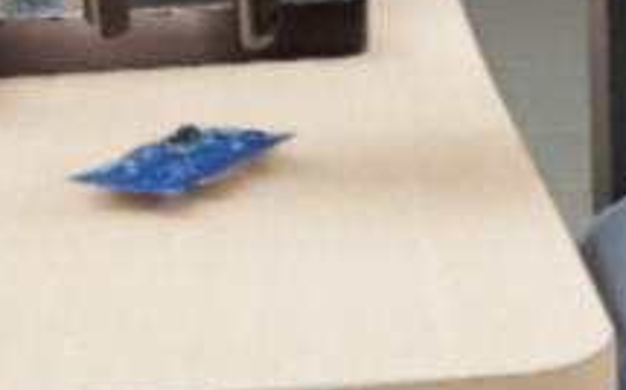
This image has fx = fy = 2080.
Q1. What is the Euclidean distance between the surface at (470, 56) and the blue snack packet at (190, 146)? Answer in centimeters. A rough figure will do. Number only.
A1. 29

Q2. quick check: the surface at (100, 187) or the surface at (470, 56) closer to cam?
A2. surface at (100, 187)

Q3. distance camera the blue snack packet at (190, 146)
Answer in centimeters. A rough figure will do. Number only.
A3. 100

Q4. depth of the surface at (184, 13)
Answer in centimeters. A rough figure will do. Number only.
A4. 124

